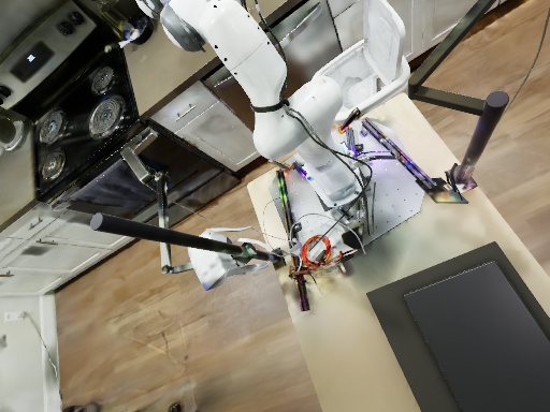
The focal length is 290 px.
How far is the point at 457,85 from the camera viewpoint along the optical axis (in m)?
1.654

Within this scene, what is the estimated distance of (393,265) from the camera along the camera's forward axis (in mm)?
908

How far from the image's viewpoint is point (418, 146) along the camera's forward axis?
960 mm

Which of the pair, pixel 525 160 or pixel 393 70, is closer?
pixel 393 70

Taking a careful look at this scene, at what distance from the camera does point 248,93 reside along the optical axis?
2.195ft

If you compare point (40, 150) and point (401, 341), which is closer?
point (401, 341)

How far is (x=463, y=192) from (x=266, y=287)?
128.8cm

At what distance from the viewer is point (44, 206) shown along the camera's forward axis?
1624 mm

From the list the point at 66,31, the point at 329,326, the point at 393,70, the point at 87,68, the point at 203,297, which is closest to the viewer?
the point at 329,326

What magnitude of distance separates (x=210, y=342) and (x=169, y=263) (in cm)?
123.2

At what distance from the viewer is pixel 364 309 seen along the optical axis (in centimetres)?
91.3

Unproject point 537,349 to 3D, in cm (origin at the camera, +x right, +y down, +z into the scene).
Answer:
(58.1, 31.7, 64.2)

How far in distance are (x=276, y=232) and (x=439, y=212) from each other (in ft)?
1.804

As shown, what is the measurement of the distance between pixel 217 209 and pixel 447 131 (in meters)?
1.553

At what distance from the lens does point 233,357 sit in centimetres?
182.8

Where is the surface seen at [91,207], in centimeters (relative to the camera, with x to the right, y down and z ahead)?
(-107.9, 0.9, 170.8)

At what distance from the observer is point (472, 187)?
849mm
